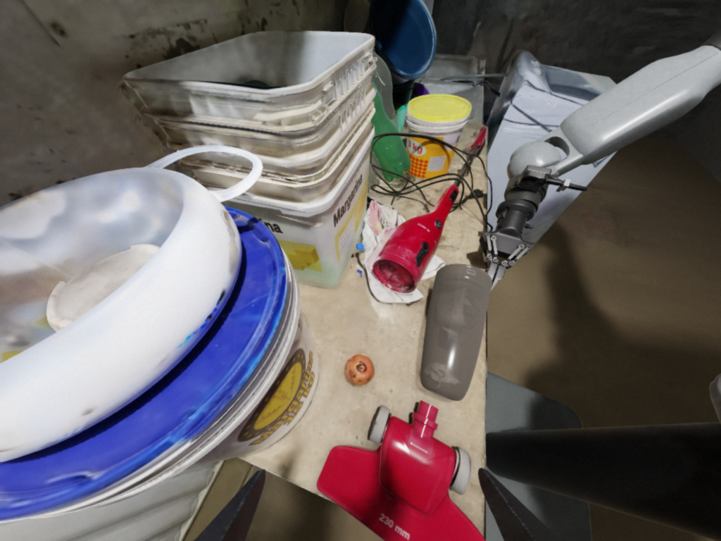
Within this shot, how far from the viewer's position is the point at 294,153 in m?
0.260

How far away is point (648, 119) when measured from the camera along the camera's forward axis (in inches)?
15.10

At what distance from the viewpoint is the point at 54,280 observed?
7.59 inches

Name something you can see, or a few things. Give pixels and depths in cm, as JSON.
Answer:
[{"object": "rectangular tub", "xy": [325, 76], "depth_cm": 24.7}, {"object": "white container", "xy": [200, 239], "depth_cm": 15.8}, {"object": "clear grey dust canister", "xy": [466, 324], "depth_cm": 36.7}, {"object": "round orange-brown produce", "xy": [361, 375], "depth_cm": 38.2}]

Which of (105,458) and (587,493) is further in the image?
(587,493)

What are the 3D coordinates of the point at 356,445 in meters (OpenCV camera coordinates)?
(-0.006, 0.274, 0.355)

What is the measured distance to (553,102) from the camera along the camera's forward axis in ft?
3.611

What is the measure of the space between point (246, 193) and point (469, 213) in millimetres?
599

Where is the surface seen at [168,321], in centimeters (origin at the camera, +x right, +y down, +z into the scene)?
(-11.8, 3.1, 13.9)

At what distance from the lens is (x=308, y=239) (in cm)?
38.8

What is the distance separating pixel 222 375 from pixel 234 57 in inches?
19.81

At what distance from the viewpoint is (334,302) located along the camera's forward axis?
50.7 cm

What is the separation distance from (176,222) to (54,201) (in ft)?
0.265

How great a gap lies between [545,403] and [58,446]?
1.299 meters

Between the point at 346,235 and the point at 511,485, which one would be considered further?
the point at 511,485

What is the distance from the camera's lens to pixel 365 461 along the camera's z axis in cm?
32.0

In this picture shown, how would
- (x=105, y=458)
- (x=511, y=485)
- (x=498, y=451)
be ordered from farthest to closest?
(x=511, y=485) > (x=498, y=451) > (x=105, y=458)

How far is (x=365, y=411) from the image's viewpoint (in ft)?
1.253
